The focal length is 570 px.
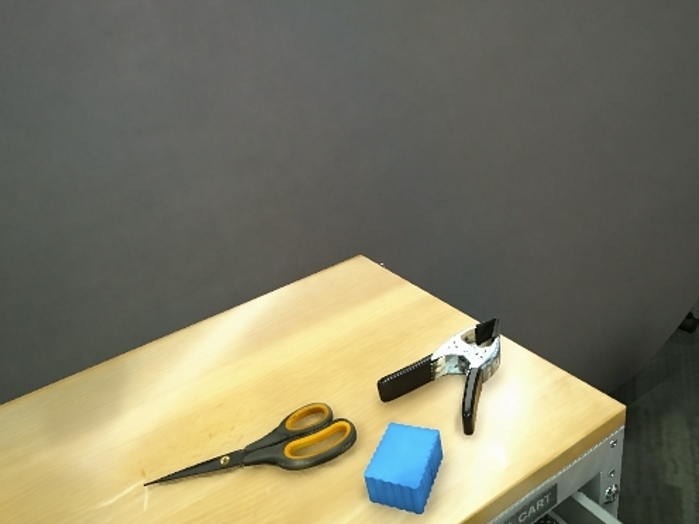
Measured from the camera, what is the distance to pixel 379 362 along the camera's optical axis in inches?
23.80

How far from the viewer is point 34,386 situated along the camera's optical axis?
876 mm

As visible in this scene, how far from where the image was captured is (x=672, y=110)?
142.8cm

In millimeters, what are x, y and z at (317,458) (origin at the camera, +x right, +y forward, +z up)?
(-27, 483, -170)

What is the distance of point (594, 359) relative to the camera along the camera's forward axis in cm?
159.4

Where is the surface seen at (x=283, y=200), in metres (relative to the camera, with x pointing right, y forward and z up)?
(-0.111, 0.984, 0.104)

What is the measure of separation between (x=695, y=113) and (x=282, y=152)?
1168mm

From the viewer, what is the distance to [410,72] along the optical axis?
1.03 meters

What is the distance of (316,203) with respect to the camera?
3.332 ft

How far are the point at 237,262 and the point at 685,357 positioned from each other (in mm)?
1530

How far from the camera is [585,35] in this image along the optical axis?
120.8cm

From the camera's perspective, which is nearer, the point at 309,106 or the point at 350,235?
the point at 309,106

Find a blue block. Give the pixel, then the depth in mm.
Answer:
[416,448], 446 mm

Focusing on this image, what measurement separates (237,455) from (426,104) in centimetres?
76.7

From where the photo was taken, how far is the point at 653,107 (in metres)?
1.39

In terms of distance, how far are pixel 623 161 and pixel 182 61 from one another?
3.515ft

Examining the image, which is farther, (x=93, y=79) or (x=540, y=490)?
(x=93, y=79)

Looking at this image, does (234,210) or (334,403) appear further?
(234,210)
